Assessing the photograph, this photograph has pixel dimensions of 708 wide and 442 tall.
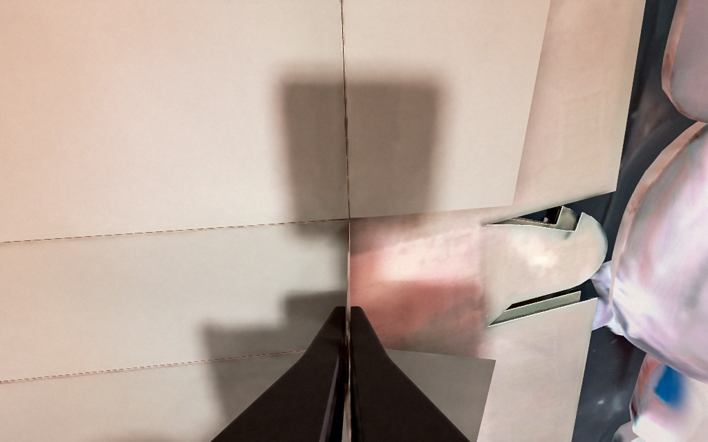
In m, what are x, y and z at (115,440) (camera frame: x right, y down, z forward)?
(-0.093, 0.086, 0.146)

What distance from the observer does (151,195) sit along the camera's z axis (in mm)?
104

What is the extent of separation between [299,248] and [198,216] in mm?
31

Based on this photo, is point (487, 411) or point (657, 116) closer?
point (657, 116)

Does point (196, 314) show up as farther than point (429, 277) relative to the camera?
No

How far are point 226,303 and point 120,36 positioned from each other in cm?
8.0

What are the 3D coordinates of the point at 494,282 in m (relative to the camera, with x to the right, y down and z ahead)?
(0.057, 0.025, 0.151)

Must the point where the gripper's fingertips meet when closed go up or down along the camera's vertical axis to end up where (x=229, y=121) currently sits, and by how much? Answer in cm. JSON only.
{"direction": "up", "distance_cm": 5.7}

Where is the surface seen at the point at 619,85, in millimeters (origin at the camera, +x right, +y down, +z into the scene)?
(86, -44, 121)

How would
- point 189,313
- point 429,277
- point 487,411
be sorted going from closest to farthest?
point 189,313, point 429,277, point 487,411

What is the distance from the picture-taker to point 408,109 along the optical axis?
10.1cm

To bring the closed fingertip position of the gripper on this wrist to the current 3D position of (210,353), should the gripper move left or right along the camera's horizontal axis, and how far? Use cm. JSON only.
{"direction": "left", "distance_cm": 4.9}

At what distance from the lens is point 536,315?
164 mm

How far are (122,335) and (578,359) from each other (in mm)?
198

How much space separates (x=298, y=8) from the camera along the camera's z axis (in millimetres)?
87

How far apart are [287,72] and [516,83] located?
61mm

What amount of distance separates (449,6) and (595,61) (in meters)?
0.058

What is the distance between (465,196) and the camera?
11.5cm

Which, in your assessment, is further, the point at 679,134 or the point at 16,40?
the point at 679,134

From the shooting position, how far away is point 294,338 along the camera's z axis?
13.3cm

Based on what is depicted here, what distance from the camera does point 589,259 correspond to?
0.154 metres

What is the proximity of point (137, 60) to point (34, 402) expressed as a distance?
0.128 m

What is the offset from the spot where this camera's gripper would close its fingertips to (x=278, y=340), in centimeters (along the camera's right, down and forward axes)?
(-2.5, 1.2, 1.8)

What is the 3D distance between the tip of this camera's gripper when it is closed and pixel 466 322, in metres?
0.068

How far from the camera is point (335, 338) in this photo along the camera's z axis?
86 millimetres

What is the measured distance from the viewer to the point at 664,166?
13.0 centimetres

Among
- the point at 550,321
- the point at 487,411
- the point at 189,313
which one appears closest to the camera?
the point at 189,313
